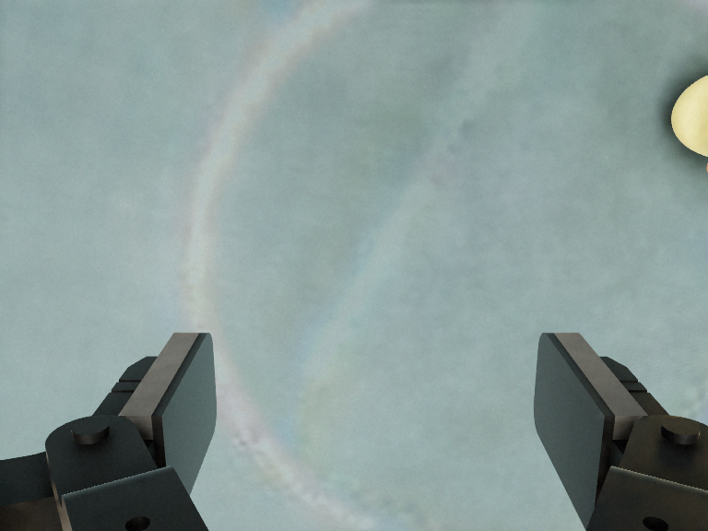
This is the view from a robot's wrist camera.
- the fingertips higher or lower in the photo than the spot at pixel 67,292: Lower
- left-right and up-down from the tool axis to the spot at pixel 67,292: Left by 102 mm, down by 14 mm
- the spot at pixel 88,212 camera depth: 233 mm
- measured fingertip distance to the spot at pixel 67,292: 140 mm
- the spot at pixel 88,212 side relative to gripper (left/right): Left
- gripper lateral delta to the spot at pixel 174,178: Left by 63 mm
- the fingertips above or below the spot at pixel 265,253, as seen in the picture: Below
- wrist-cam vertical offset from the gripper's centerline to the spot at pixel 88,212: Up by 13 mm
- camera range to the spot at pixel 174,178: 230 mm
